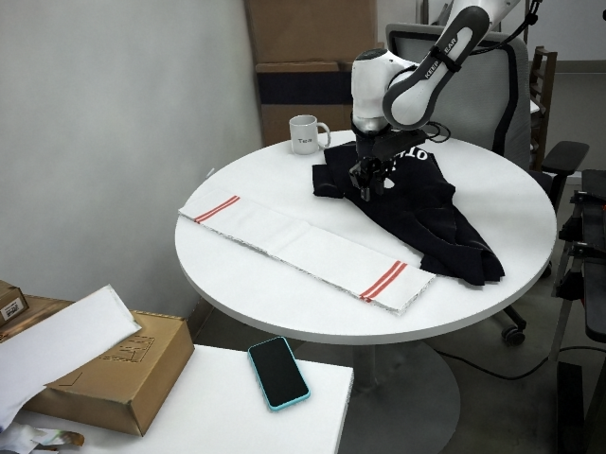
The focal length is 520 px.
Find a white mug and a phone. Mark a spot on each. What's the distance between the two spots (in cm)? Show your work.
White mug: pixel (310, 141), depth ≈ 152.6 cm
Phone: pixel (273, 361), depth ≈ 87.9 cm
Gap across the image ≈ 48.8 cm
Depth gap = 152.6 − 87.9 = 64.7 cm
Distance = √(gap across the image² + depth gap²) = √(48.8² + 64.7²) = 81.0 cm
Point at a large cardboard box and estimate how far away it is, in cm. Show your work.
Location: (157, 351)
Edges: (96, 356), (153, 420)
Apparent size = √((153 − 96)² + (420 − 356)²) = 86 px
Physical size ≈ 13.6 cm
Distance = focal length × physical size / apparent size = 520 × 13.6 / 86 = 82.2 cm
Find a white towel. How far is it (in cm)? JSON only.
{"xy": [324, 265], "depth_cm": 109.2}
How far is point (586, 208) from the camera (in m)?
1.17
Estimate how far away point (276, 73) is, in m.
2.31
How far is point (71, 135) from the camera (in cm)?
129.1
